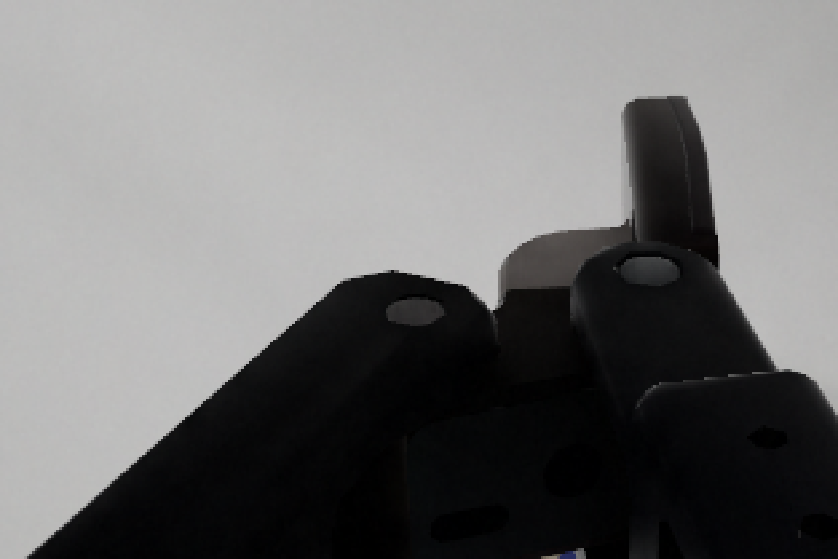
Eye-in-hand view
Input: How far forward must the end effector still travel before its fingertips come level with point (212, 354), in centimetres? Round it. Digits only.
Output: 13
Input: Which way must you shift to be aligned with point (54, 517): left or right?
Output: left
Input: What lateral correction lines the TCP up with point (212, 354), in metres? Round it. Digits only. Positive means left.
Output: 0.10
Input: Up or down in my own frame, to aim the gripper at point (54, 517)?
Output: down
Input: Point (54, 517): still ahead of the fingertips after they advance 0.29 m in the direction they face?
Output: No.
